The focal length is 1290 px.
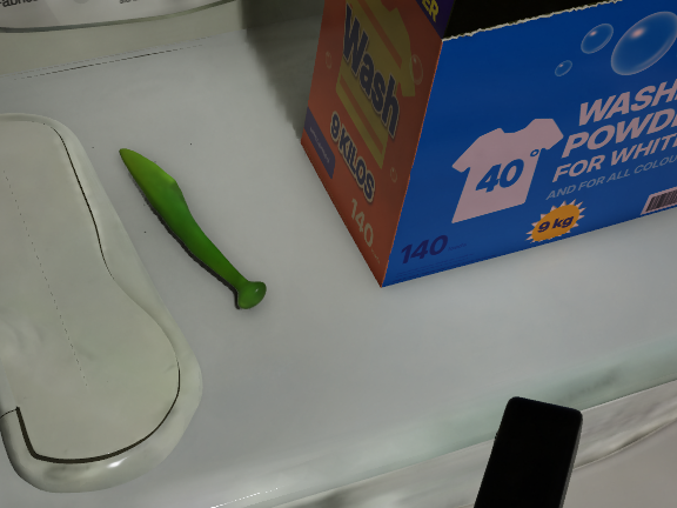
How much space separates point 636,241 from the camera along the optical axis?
98.0 centimetres

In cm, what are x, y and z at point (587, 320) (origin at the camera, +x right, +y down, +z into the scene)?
(17.8, 4.8, 92.5)

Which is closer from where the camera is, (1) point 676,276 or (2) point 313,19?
(1) point 676,276

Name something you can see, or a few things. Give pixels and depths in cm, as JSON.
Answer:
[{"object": "dispenser lid", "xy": [112, 374], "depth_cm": 83.9}, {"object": "green utensil", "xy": [171, 193], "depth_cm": 94.1}]

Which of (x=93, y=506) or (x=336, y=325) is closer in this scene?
(x=93, y=506)

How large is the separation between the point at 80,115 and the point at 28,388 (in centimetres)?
26.1

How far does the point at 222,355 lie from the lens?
0.870m

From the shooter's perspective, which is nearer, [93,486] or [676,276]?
[93,486]

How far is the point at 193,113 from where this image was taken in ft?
3.331

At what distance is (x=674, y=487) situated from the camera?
0.889 metres

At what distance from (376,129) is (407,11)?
107mm

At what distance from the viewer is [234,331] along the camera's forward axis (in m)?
0.884

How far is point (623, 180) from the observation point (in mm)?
945

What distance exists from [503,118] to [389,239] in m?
0.121

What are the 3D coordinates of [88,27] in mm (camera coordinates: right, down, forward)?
(-201, -182, 1032)

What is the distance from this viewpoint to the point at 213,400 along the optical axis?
846mm

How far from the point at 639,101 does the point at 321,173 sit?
24.5cm

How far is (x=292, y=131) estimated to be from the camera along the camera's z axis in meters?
1.015
